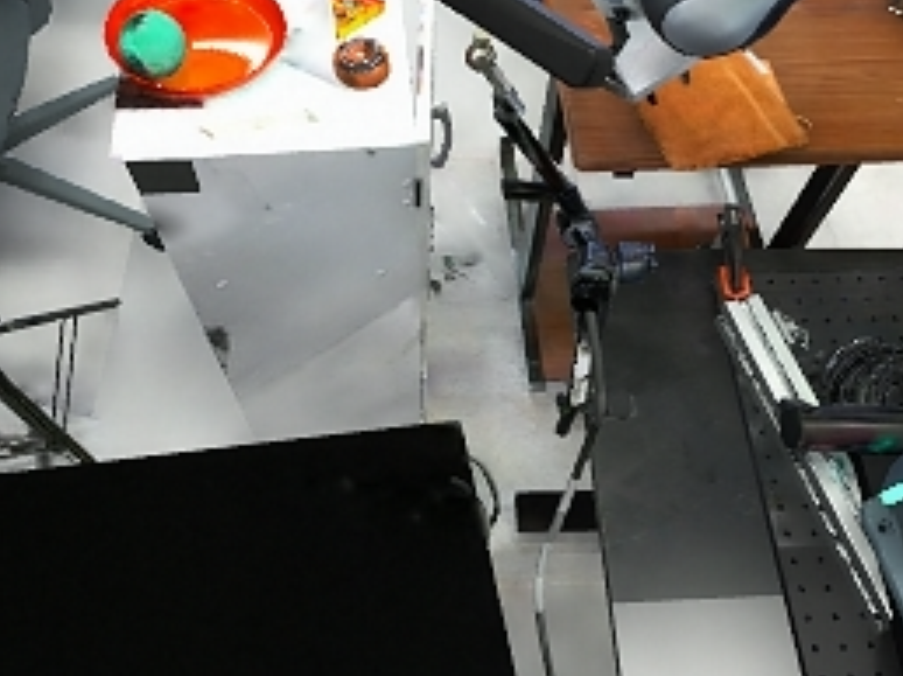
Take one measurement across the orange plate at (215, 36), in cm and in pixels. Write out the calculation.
Actual span ≈ 18.6 cm
Edge pixels: (105, 33), (286, 33)
Span in the image = 286 - 105 = 181 px
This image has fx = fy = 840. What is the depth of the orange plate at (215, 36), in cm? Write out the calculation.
Depth = focal length · actual span / span in the image = 840 · 18.6 / 181 = 86.3 cm
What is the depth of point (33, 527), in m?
0.771
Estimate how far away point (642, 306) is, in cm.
91.3
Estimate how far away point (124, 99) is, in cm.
85.6
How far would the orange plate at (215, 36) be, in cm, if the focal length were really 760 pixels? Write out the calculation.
Depth = focal length · actual span / span in the image = 760 · 18.6 / 181 = 78.1 cm
